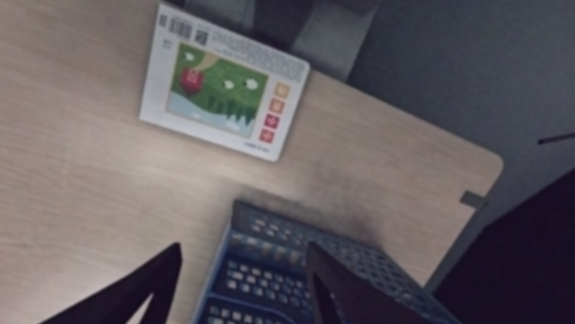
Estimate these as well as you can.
how far till the fingertips are even with the white book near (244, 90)
A. 1.9 in
B. 7.5 in
C. 14.8 in
D. 3.8 in
B
Gripper pointing at the white book with under 1.3 in of offset from its axis?
A. Yes
B. No
B
Report pixel (249, 311)'s offset above or below the gripper's aim line in the end effector's frame.
A. down 10.0 in
B. up 10.0 in
A
if the hand moves 2 in straight ahead, does it still fall short of pixel (249, 311)
A. No
B. Yes
B
